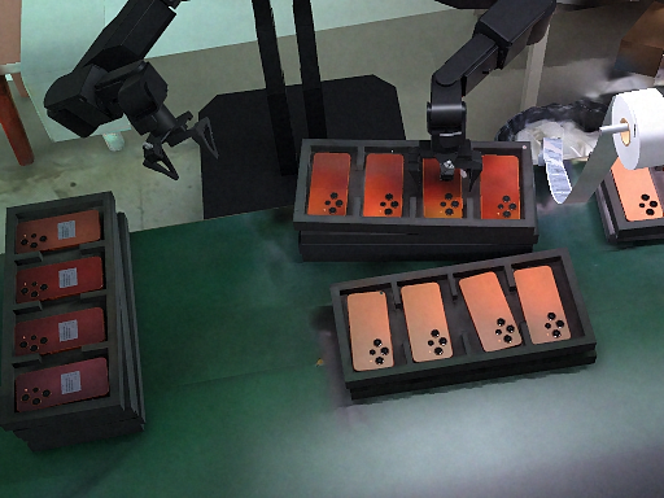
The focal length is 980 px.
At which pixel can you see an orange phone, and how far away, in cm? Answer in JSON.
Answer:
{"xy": [384, 197], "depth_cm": 202.0}

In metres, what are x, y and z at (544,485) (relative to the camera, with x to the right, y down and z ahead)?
(0.389, 0.435, 1.801)

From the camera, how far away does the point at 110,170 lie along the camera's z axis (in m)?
3.193

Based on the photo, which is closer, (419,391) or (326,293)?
(419,391)

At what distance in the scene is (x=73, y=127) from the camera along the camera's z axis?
2077 millimetres

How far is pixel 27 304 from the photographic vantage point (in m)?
1.891

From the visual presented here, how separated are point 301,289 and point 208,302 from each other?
7.78 inches

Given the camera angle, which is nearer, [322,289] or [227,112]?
[322,289]

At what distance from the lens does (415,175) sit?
6.416 ft

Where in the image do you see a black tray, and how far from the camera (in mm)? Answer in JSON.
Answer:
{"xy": [569, 288], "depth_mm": 1941}

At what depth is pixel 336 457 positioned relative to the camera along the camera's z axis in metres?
1.858

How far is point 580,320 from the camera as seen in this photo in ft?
6.232

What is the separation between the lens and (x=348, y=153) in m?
2.093

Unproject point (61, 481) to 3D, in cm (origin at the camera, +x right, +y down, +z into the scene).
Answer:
(-51.5, 44.3, 186.7)

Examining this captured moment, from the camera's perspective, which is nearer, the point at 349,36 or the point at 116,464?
the point at 116,464

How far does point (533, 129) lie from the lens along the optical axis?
2466 mm

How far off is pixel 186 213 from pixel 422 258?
1.213 metres

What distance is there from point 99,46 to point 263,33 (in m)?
0.443

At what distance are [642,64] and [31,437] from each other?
231.3 centimetres
